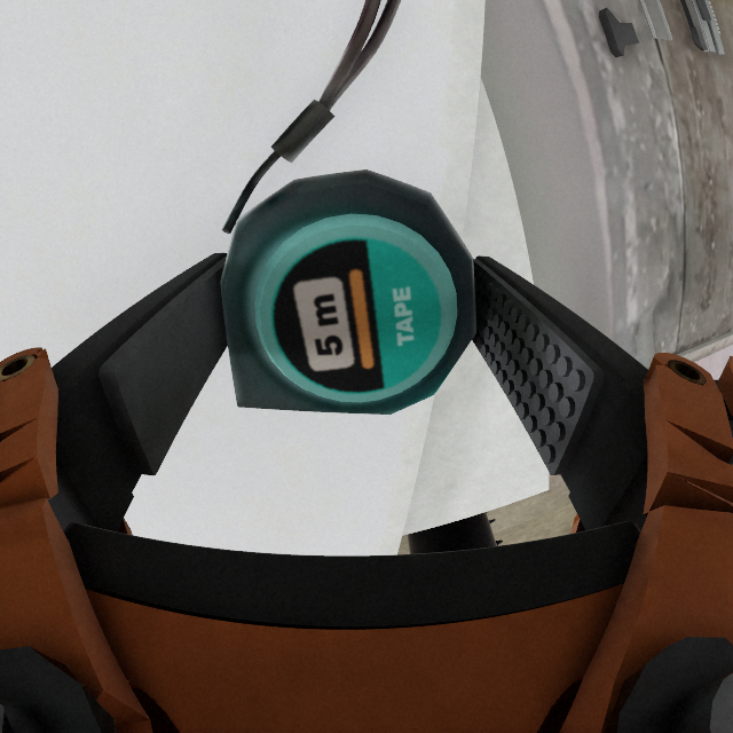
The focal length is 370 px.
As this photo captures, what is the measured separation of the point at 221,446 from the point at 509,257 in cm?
19.2

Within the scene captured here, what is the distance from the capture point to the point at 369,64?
4.50 inches

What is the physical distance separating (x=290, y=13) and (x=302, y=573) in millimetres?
177

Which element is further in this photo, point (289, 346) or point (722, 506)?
point (289, 346)

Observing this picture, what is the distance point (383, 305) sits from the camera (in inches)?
3.13

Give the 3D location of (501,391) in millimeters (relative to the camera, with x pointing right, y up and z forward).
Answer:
(82, -15, 217)

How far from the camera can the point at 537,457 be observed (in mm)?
249

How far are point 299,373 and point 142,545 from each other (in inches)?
2.68

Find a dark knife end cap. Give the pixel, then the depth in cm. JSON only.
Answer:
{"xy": [619, 39], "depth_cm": 12.7}

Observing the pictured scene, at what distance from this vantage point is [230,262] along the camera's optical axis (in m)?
0.077

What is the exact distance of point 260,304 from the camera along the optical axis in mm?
78

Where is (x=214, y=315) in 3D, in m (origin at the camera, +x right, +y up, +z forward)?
(-0.035, 0.012, 0.081)

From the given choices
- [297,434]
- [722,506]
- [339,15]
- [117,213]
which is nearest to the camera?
[722,506]

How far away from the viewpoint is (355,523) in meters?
0.247

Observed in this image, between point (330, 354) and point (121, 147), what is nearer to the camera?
point (330, 354)

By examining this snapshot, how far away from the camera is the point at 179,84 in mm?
111

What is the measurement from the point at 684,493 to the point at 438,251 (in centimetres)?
6.7

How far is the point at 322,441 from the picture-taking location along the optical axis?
20.7cm
